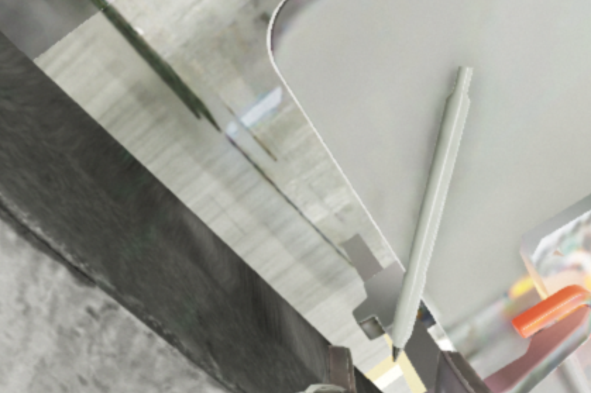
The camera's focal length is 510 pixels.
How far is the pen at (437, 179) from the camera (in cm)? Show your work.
Actual span ≈ 14.3 cm
Opposite edges: (393, 361), (465, 67)
Span in pixels = sqrt((465 - 393)^2 + (361 - 67)^2) = 303 px
Depth = focal length * actual span / span in pixels = 510 * 14.3 / 303 = 24.1 cm
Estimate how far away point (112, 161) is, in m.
0.273
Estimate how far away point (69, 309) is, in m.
0.193
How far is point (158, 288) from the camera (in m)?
0.221
